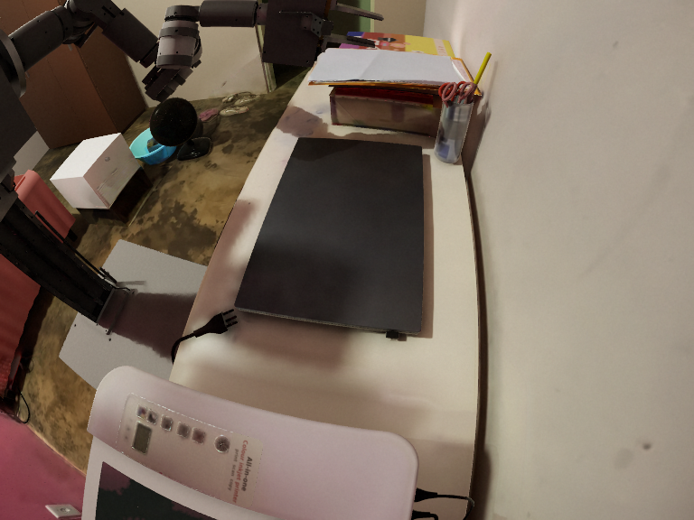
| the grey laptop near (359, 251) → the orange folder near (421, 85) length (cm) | 34.8 |
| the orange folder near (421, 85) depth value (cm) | 49.7 |
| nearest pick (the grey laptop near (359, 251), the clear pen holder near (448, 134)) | grey laptop |
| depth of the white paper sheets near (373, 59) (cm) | 56.1 |
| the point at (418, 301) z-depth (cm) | 38.0 |
